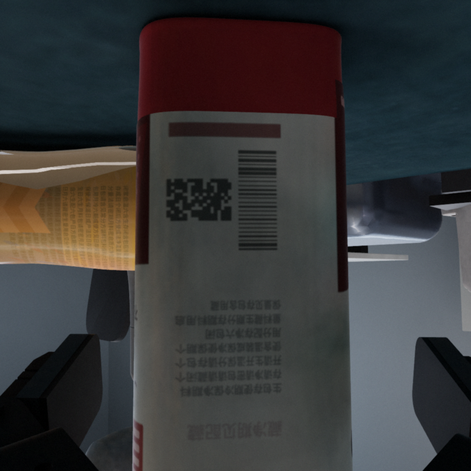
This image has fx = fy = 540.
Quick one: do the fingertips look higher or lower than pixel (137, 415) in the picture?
higher
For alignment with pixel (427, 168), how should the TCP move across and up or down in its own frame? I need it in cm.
11.4 centimeters to the right / 3.5 centimeters up
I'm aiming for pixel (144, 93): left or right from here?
left
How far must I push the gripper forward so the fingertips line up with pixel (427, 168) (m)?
approximately 0.222 meters
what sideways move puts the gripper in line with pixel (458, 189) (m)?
0.178 meters to the right
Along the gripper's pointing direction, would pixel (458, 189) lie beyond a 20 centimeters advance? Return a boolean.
true
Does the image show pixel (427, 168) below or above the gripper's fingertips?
above
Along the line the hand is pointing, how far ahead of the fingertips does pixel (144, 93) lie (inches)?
approximately 0.3 inches
